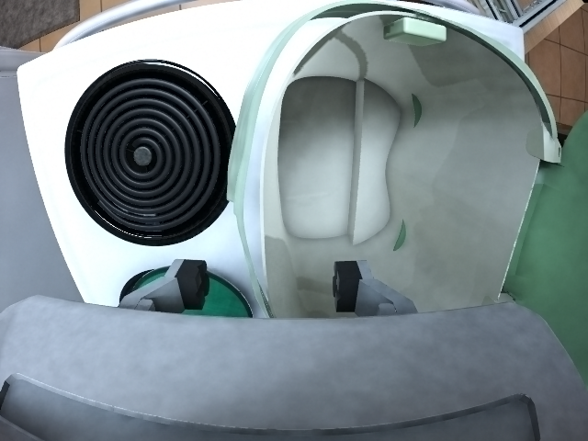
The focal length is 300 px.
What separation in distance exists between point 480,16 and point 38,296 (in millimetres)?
533

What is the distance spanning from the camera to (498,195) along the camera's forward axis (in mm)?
192

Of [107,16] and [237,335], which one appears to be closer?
[237,335]

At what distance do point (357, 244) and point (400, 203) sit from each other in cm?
8.1

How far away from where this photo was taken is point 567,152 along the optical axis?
147mm

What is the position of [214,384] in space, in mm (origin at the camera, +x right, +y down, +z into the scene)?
(-19, 39, 64)

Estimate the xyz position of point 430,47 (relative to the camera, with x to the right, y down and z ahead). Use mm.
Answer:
(94, -119, 170)

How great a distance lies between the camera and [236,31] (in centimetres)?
29.6

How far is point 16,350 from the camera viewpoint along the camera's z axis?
0.198 feet

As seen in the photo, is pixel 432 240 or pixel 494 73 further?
pixel 432 240

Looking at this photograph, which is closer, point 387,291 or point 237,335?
point 237,335

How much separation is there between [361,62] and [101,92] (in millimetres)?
307

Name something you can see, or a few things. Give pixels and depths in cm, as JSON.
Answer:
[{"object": "heating element", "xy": [144, 158], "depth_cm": 33.3}]

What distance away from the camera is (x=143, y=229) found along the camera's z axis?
36.9cm

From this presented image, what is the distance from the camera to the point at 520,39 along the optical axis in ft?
1.048

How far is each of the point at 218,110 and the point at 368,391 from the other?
0.333m

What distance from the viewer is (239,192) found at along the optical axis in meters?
0.201

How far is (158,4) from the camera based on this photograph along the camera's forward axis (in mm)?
316
